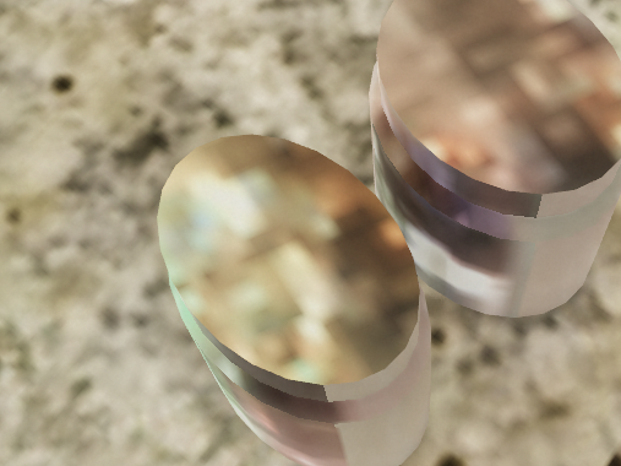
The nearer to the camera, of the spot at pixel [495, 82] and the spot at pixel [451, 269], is the spot at pixel [495, 82].
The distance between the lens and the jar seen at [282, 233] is 19.0 cm.
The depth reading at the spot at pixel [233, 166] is 19.5 cm.
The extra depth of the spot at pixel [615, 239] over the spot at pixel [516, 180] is 6.3 cm.
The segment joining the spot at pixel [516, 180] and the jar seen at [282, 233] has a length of 3.9 cm.
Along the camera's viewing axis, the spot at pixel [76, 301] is 25.5 cm out.
